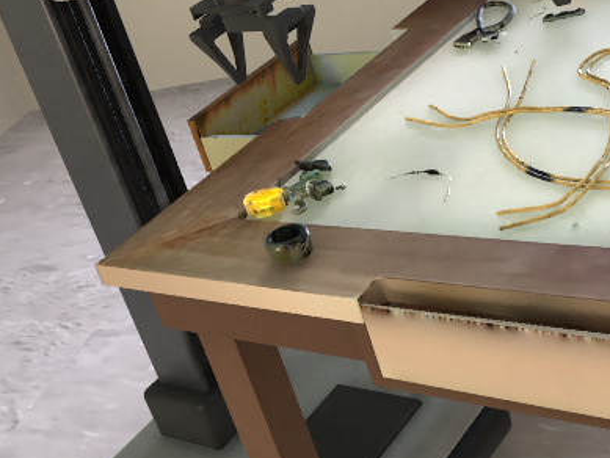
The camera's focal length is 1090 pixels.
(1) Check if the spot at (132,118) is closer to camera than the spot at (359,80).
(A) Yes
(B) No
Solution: (B)
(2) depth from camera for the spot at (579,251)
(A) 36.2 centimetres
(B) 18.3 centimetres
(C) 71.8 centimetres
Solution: (C)
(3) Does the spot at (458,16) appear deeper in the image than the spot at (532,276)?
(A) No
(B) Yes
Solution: (B)
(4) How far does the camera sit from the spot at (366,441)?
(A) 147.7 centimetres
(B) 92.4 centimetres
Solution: (A)
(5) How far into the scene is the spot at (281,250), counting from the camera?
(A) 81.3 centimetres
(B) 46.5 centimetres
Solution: (A)
